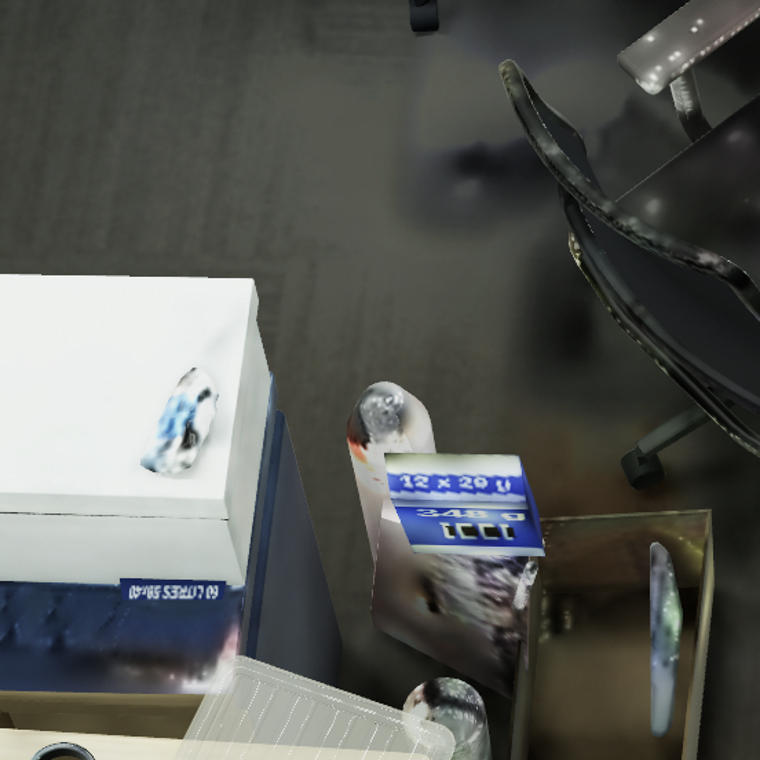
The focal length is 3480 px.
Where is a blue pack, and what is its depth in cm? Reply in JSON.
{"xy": [497, 508], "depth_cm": 457.5}
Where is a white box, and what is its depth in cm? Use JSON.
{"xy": [92, 366], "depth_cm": 441.7}
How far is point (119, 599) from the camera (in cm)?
452.1
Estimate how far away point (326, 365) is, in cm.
554.7
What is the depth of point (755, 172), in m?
5.068
